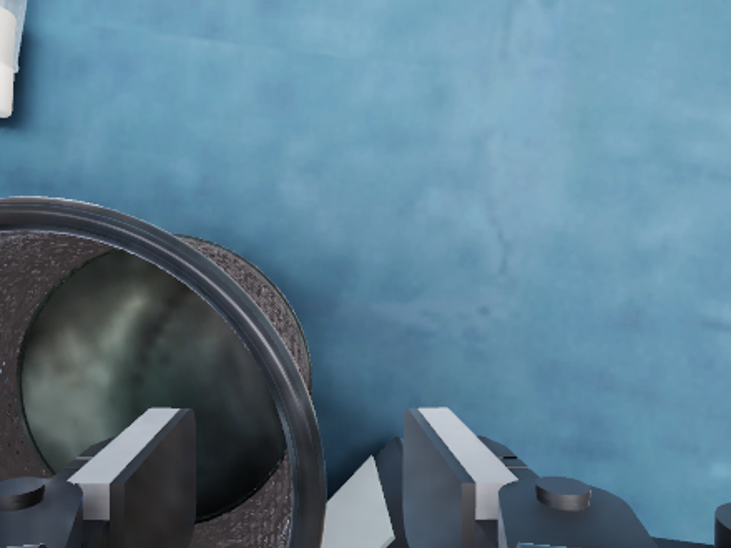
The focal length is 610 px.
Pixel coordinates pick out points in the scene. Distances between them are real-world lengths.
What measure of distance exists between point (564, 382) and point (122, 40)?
0.527 feet

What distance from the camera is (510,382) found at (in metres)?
0.18

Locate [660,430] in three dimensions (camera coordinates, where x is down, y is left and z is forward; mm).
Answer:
(45, -84, 185)

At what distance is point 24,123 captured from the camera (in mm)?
168

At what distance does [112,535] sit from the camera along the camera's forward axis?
65 millimetres

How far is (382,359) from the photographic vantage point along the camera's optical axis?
0.18 meters

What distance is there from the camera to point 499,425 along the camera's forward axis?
18.2 centimetres

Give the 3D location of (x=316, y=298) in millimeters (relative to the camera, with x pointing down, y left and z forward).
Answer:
(7, 14, 176)

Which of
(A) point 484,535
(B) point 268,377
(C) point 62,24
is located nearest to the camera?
(A) point 484,535

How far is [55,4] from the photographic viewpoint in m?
0.17

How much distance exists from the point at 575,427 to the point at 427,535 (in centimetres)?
11.1

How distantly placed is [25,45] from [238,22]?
2.42 inches

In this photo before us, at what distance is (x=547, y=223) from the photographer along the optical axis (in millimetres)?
181

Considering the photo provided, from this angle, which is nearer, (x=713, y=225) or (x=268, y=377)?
(x=268, y=377)

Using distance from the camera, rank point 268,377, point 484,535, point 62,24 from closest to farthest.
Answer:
point 484,535 < point 268,377 < point 62,24

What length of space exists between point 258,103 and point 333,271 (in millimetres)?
53

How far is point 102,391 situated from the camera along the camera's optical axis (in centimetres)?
16.9

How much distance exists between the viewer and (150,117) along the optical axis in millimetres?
171

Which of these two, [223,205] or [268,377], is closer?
[268,377]

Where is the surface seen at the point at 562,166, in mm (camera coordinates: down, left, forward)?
(-31, -56, 181)

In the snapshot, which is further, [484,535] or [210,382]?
[210,382]

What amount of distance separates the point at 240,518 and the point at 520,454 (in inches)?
3.23

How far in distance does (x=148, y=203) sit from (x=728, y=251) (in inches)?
6.57
